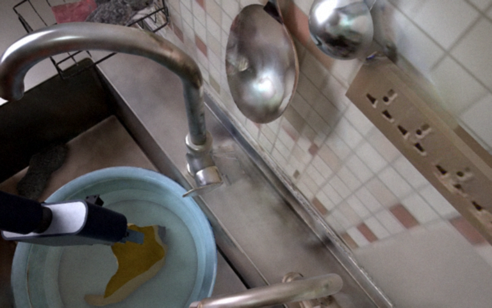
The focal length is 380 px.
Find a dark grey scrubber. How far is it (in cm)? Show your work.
Pixel: (32, 187)
Edges: (30, 160), (49, 175)
Size in pixels = √((49 - 30)² + (175 - 160)²) = 24 px
Physical size ≈ 5.3 cm
Depth = focal length × physical size / size in pixels = 380 × 5.3 / 24 = 83.9 cm
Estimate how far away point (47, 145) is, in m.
0.854
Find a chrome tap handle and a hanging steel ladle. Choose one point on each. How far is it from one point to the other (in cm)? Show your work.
Chrome tap handle: at (209, 174), depth ≈ 55.6 cm
Hanging steel ladle: at (275, 56), depth ≈ 40.5 cm
Offset in the image plane ≈ 16.0 cm
Depth offset = 55.6 - 40.5 = 15.1 cm
Distance = √(offset in the image plane² + depth offset²) = √(16.0² + 15.1²) = 22.0 cm
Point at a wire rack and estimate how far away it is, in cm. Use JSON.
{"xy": [53, 61], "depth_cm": 54.0}
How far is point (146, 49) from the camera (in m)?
0.341
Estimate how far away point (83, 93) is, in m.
0.805
